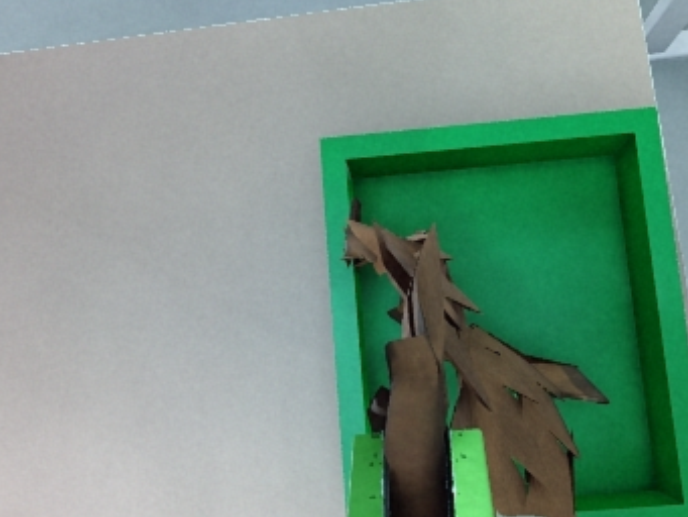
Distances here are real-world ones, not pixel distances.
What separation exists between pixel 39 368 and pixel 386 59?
46.7cm

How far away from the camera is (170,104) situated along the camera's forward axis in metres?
0.752

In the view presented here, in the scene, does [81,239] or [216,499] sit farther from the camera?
[81,239]

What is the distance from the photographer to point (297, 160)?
0.729m

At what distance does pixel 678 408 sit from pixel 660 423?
36 mm

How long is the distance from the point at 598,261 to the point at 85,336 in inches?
20.08

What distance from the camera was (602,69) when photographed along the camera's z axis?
28.00 inches

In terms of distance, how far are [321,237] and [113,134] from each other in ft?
0.799

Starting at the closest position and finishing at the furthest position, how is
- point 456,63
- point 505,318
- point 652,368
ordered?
point 652,368 → point 505,318 → point 456,63

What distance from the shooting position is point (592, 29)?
71.9 cm

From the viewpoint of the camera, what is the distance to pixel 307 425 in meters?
0.689

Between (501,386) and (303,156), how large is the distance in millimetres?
361

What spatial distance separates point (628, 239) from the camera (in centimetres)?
66.8

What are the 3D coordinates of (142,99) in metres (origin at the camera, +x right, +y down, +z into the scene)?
(-0.209, -0.164, 0.756)

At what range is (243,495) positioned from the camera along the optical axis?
685mm

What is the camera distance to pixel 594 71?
0.712 m

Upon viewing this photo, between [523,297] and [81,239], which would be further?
[81,239]

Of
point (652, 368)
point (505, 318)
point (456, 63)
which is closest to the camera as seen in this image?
point (652, 368)

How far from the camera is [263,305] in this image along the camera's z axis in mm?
710

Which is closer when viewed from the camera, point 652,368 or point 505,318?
point 652,368

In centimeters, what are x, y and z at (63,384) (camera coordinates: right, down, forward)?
(-27.7, 12.5, 71.9)

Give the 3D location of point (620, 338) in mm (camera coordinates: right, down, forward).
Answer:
(263, 76, 667)

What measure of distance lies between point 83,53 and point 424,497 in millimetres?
742
